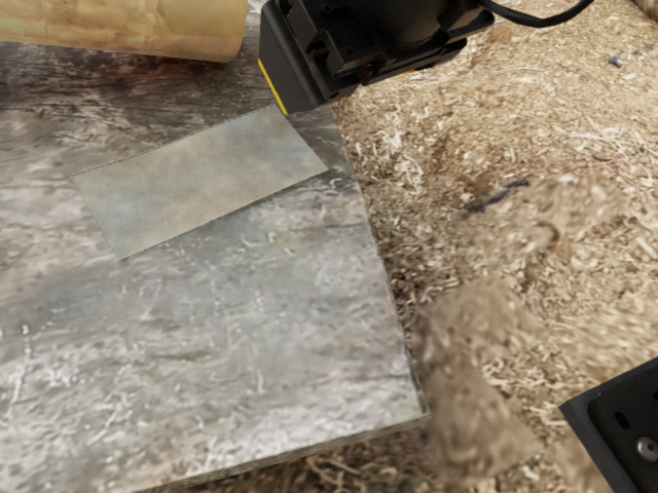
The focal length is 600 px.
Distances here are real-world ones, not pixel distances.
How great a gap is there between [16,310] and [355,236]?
0.20 meters

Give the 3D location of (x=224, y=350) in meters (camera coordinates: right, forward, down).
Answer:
(-0.056, 0.325, 0.056)

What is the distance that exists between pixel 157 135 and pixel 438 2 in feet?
0.71

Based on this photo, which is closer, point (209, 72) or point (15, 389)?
point (15, 389)

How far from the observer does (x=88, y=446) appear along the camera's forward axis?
28.8 cm

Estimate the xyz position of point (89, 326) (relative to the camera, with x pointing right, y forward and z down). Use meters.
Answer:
(-0.127, 0.321, 0.042)

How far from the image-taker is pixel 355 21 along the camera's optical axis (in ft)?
0.93

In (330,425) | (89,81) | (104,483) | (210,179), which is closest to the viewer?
(104,483)

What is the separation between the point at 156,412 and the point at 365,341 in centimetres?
11.7

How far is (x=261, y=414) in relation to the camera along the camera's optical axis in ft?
1.01

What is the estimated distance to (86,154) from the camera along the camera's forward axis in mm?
384

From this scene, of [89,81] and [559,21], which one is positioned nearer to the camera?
[559,21]

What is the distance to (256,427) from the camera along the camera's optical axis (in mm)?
305

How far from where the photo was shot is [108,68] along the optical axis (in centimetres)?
43.0

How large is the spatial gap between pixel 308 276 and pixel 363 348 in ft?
0.18

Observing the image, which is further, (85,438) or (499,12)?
(85,438)

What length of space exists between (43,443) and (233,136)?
221 millimetres

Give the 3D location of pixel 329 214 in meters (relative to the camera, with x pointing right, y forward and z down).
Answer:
(0.000, 0.387, -0.021)

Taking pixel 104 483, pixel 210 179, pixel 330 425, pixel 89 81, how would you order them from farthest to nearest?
pixel 89 81 → pixel 210 179 → pixel 330 425 → pixel 104 483

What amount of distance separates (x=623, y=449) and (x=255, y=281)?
0.22 meters

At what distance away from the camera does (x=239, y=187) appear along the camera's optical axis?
1.263 ft

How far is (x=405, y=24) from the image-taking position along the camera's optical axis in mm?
274

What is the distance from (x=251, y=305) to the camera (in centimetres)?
34.2
